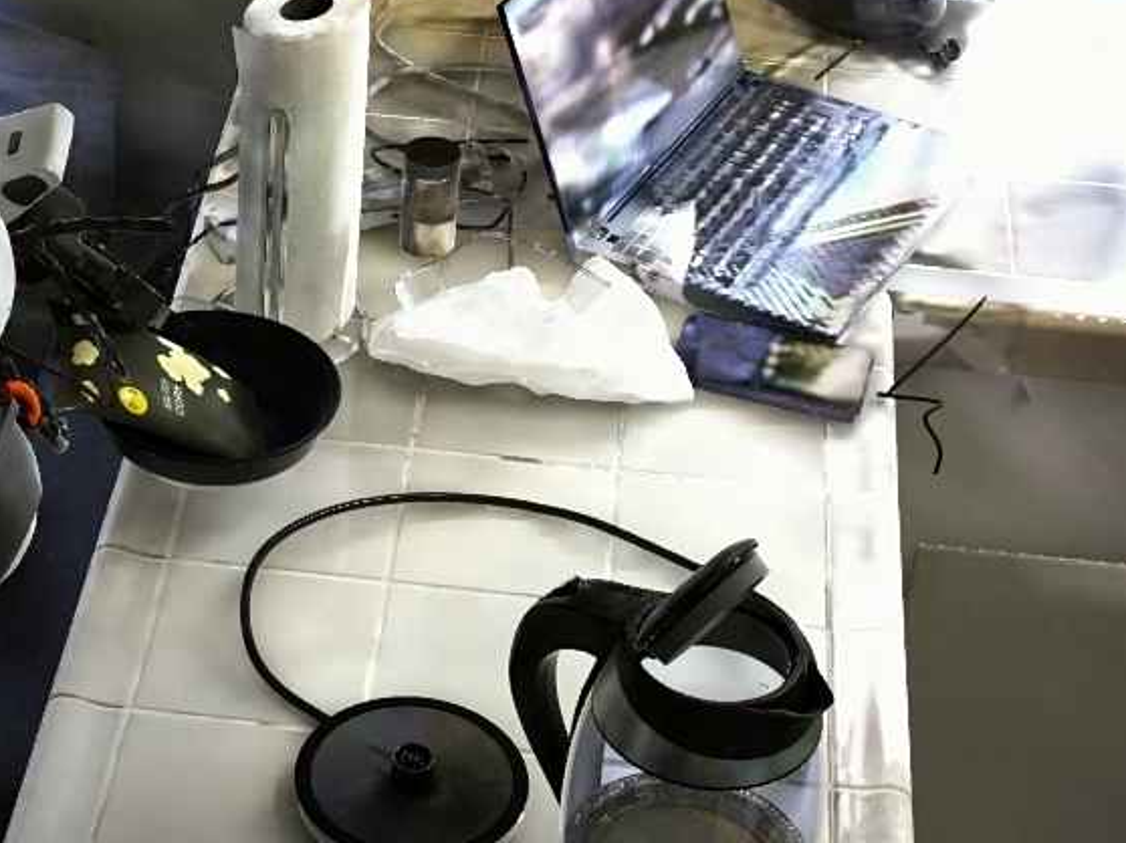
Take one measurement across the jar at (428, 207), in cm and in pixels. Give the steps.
True span ≈ 10.1 cm
Edge pixels: (426, 260), (433, 136)
Apparent span = √((433 − 426)² + (260 − 136)²) = 124 px
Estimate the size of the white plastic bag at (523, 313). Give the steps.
True span ≈ 21.1 cm
Edge pixels: (397, 296), (667, 334)
Apparent span = √((667 − 397)² + (334 − 296)²) = 273 px
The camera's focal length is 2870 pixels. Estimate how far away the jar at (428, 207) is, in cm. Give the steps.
Distance from the camera = focal length × true span / apparent span = 2870 × 10.1 / 124 = 233.8 cm
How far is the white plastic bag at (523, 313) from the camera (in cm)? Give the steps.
Distance from the camera = focal length × true span / apparent span = 2870 × 21.1 / 273 = 221.8 cm
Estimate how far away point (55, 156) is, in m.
1.95
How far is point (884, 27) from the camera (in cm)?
262.8
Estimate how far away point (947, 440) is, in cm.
240.8
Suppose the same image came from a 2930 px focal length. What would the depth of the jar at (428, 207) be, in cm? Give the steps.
Distance from the camera = focal length × true span / apparent span = 2930 × 10.1 / 124 = 238.7 cm
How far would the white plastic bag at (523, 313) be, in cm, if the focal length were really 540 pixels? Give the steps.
Distance from the camera = focal length × true span / apparent span = 540 × 21.1 / 273 = 41.7 cm
